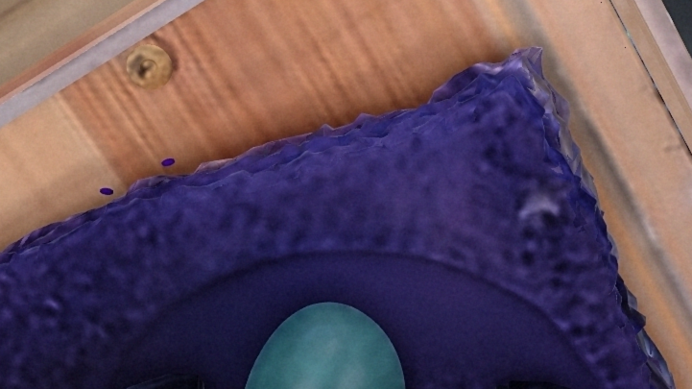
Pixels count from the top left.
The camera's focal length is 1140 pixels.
depth of point column 531, row 352
Options: 332 millimetres | 173 millimetres
173 millimetres

Tell me how far into the scene point column 44, row 265 sits, measured from the camera.
Options: 169 millimetres | 36 millimetres | 368 millimetres | 78 millimetres
169 millimetres

Is the gap between the camera and point column 482, row 281 smaller than 230 millimetres?
Options: No | Yes
Yes

Estimate how far from the lens point column 224, row 206 is.
Options: 164 millimetres | 310 millimetres
164 millimetres

Find the depth of point column 140, row 264.
Options: 168 millimetres | 79 millimetres
168 millimetres

distance point column 44, row 265 and point column 224, row 206
Options: 29 millimetres | 112 millimetres | 57 millimetres
29 millimetres

distance from camera to point column 249, row 292?
Options: 274 millimetres | 706 millimetres | 440 millimetres | 171 millimetres
171 millimetres

